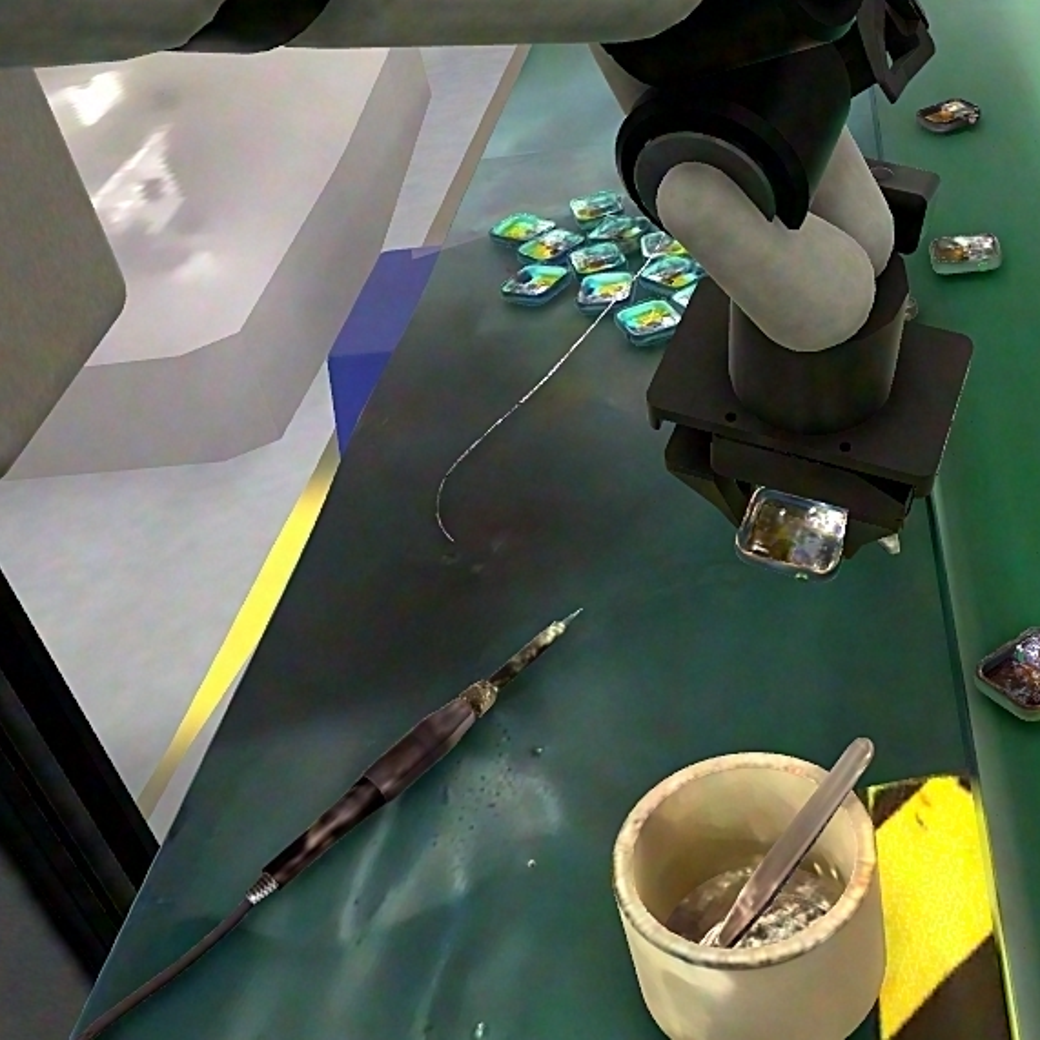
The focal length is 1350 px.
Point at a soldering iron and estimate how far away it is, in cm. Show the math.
Position in the image: (419, 756)
Edge pixels: (249, 898), (578, 610)
Size in the image = sqrt((578 - 249)^2 + (898 - 610)^2) = 437 px
True size: about 18.6 cm
Depth = focal length * true size / size in the image = 1350 * 18.6 / 437 = 57.5 cm
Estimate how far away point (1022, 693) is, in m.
0.558
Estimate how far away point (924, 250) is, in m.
0.896
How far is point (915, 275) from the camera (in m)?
0.870
